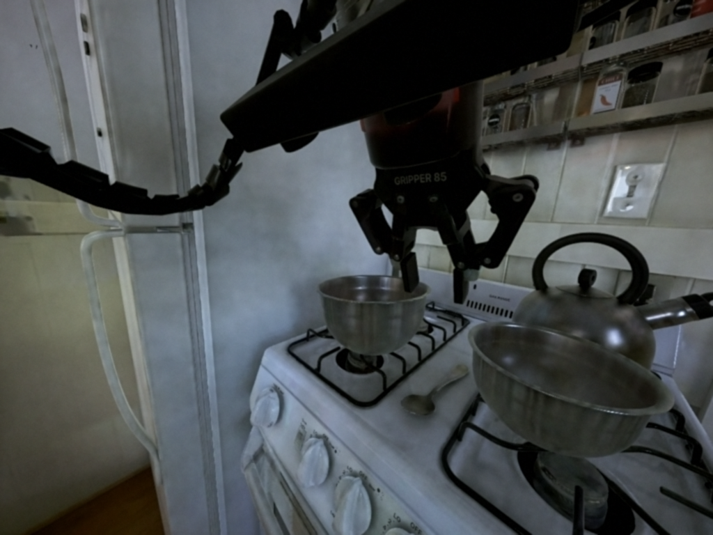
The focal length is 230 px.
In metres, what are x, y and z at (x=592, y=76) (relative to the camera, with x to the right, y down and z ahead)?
(0.540, -0.435, 0.536)

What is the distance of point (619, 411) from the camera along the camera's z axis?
19.3 cm

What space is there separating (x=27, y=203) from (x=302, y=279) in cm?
95.3

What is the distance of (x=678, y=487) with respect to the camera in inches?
10.72

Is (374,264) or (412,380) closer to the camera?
(412,380)

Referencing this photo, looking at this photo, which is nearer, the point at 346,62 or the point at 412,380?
the point at 346,62

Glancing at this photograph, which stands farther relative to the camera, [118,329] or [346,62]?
[118,329]

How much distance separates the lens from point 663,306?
0.35 meters

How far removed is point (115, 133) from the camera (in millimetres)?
331

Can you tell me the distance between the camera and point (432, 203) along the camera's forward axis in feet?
0.54

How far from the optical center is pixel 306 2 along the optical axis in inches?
3.66

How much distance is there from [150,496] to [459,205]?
162.4 centimetres

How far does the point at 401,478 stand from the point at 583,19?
368 millimetres

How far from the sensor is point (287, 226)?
21.90 inches

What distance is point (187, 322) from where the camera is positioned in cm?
44.6

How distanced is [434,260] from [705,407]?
662mm

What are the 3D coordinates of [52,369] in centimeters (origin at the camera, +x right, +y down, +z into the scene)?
(-110.5, 37.1, 85.4)
